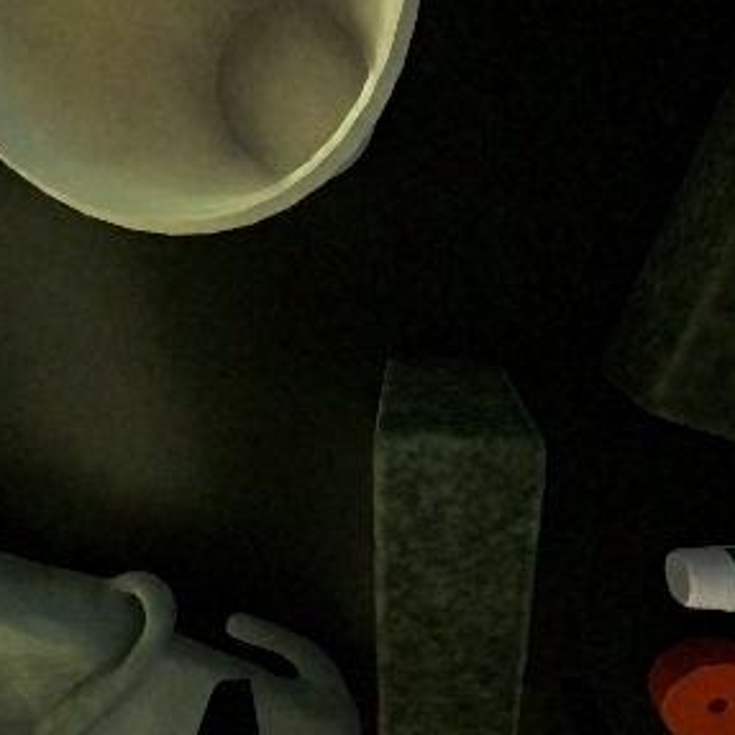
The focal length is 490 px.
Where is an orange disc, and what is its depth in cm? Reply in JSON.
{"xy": [713, 667], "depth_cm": 15.0}
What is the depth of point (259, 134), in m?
0.113
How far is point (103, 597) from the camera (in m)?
0.136
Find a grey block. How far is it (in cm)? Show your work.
Pixel: (436, 567)
Edge pixels: (373, 545), (537, 545)
Span in pixels = 537 - 373 = 164 px
Actual span ≈ 3.0 cm
Depth = focal length · actual span / span in pixels = 490 · 3.0 / 164 = 9.0 cm
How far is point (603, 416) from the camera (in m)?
0.139
